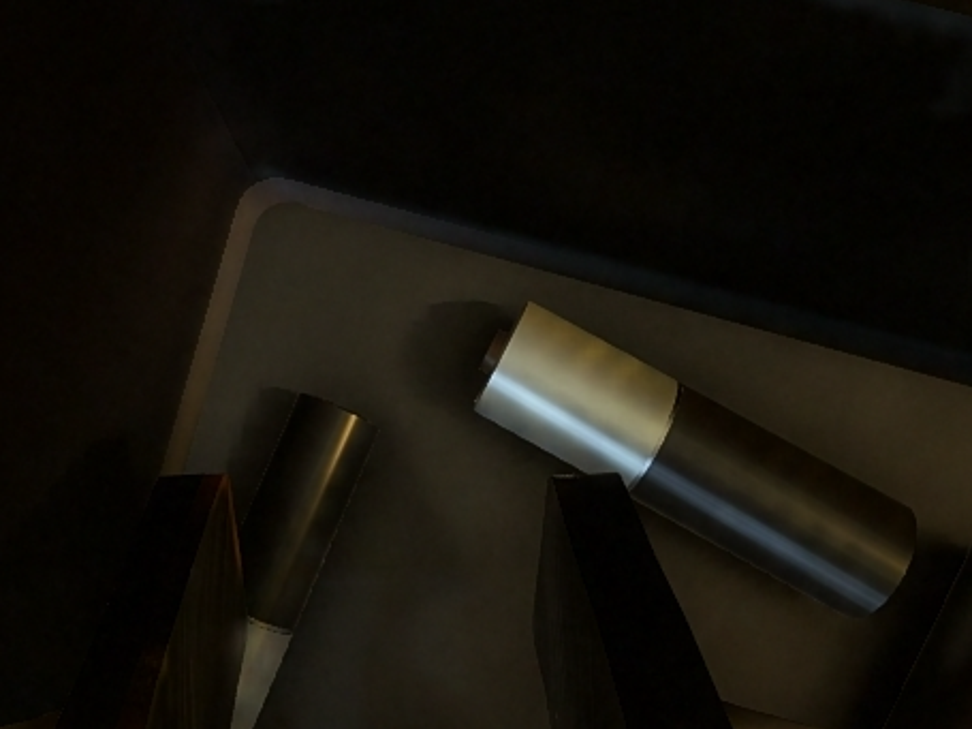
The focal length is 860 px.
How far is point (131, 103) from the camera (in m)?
0.085
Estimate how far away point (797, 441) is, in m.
0.107
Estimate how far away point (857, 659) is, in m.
0.104
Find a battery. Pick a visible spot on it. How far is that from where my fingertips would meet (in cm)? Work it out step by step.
Where the fingertips would meet: pixel (389, 548), depth ≈ 8.6 cm
Battery: pixel (767, 518), depth ≈ 9.3 cm
Ahead = object depth - fingertip depth = 9.3 - 8.6 = 0.7 cm
Right of the fingertips ≈ 4.1 cm
Down from the fingertips ≈ -0.2 cm
Distance = sqrt(ahead^2 + right^2 + down^2) = sqrt(0.7^2 + 4.1^2 + (-0.2)^2) = 4.2 cm
